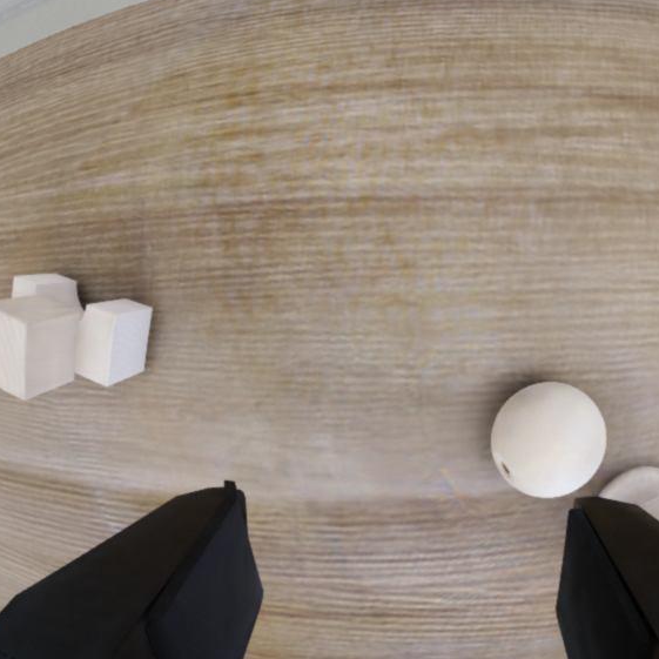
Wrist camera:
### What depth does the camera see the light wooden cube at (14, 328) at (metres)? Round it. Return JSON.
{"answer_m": 0.15}

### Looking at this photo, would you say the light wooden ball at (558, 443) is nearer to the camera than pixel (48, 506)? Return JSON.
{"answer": true}

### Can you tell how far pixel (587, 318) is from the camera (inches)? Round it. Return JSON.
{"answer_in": 7}

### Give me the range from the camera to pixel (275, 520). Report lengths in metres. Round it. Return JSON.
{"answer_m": 0.21}

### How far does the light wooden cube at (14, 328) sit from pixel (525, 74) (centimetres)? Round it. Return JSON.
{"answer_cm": 21}

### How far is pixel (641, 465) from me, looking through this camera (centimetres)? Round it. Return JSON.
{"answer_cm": 17}

